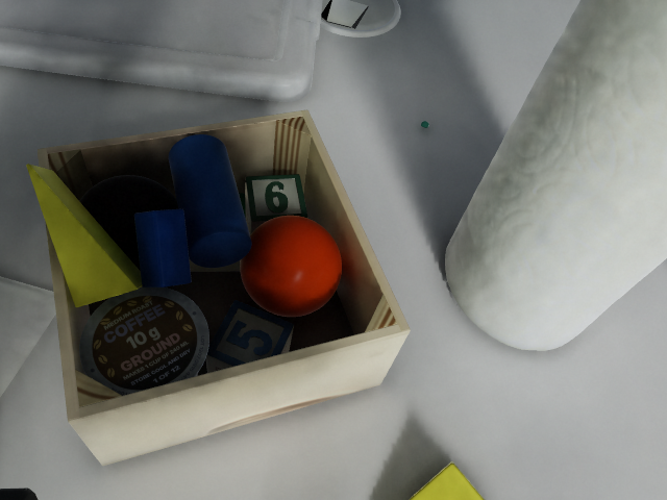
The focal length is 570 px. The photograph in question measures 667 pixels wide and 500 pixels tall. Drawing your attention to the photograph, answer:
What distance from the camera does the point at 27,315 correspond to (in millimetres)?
276

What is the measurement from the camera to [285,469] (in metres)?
0.256

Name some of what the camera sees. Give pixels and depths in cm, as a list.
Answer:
- long blue cylinder (214,221): 24.8 cm
- orange ball (290,258): 25.6 cm
- yellow triangle block (90,245): 22.4 cm
- blue block (153,233): 23.1 cm

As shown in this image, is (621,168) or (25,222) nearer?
(621,168)

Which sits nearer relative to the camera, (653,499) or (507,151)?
(507,151)

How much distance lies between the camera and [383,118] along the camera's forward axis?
392 millimetres

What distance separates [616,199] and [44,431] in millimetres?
253

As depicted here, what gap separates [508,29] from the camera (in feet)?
1.544

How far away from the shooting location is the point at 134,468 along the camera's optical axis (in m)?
0.247

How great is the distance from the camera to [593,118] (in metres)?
0.201

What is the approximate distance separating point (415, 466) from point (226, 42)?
0.979ft

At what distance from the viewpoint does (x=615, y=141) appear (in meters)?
0.198

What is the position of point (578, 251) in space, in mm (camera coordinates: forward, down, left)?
(238, 1, -100)

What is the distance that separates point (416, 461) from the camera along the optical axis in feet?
0.875

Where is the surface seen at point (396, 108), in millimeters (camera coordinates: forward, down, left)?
(399, -98, -43)

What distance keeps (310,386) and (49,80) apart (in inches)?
10.68

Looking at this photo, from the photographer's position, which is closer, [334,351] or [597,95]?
[597,95]

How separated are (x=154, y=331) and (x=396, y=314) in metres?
0.099
